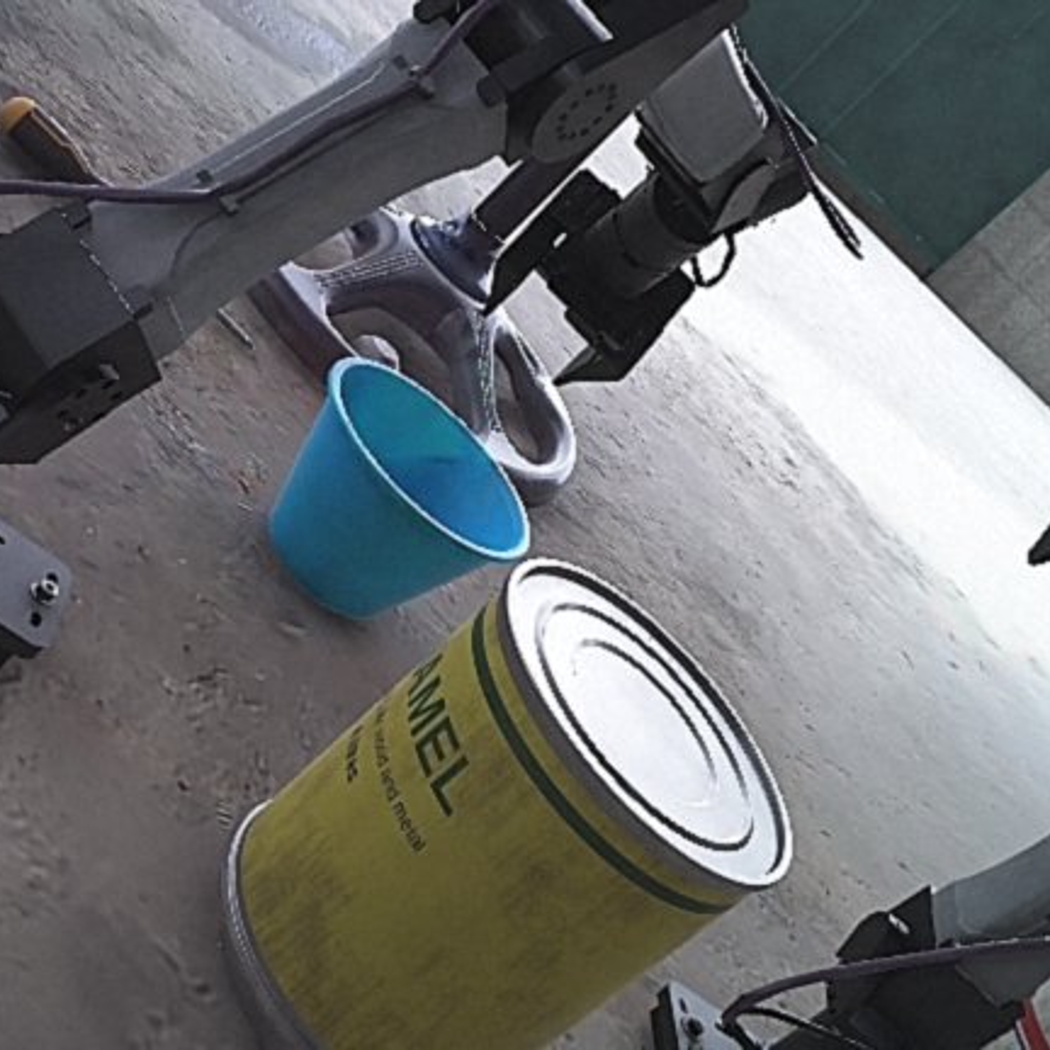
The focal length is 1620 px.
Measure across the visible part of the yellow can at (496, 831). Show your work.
Real span ≈ 25.8 cm
Edge pixels: (243, 1013), (709, 679)
Span in the image = sqrt((709 - 243)^2 + (1013 - 679)^2) = 573 px
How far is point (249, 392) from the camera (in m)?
1.137
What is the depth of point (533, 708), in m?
0.625
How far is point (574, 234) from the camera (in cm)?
111.3
